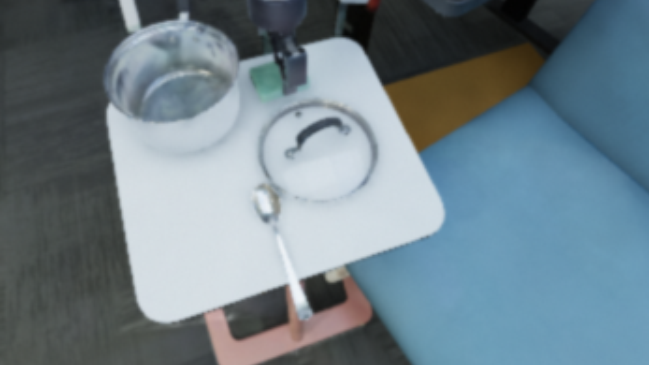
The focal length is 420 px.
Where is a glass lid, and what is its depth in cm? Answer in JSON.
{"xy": [311, 141], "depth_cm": 56.7}
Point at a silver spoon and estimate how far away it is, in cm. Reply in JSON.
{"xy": [266, 206], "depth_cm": 54.7}
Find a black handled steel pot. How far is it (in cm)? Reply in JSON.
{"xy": [199, 96], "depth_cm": 64.0}
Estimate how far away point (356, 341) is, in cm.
102.5
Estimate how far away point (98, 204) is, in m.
1.217
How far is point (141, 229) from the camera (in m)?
0.537
